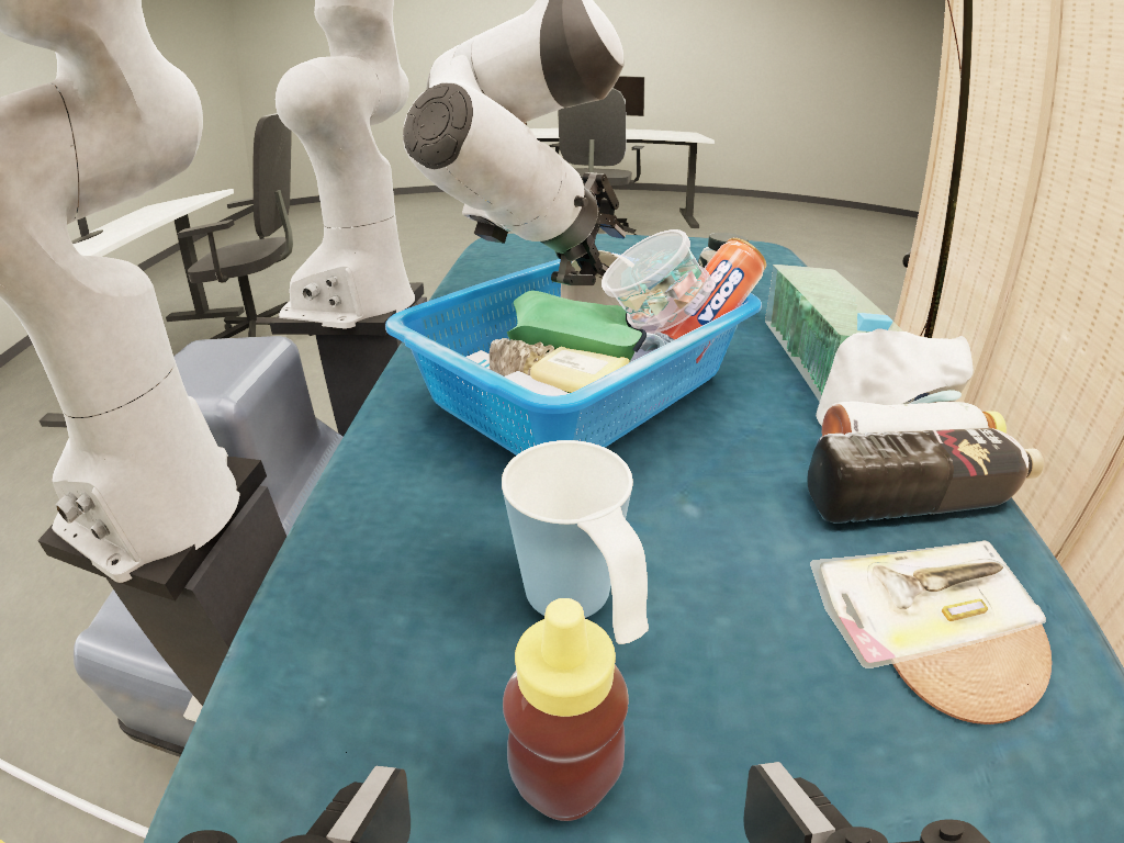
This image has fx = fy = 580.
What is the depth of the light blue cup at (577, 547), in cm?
40.3
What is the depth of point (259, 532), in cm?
49.6
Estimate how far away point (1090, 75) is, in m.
0.664
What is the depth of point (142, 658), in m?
0.665
